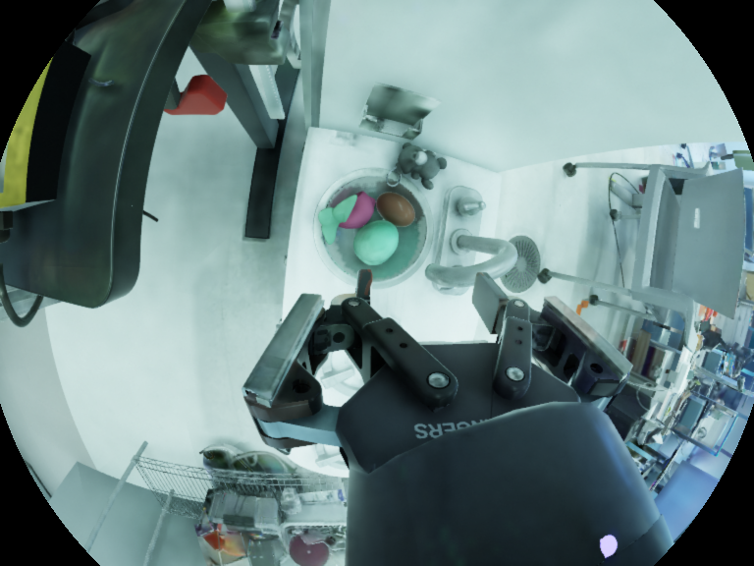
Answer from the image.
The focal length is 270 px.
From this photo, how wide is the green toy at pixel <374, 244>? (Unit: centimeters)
My estimate is 6.7 cm.
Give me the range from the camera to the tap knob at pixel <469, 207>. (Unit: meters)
That's 0.318 m.
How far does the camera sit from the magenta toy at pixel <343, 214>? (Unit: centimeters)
About 33.6 cm from the camera.
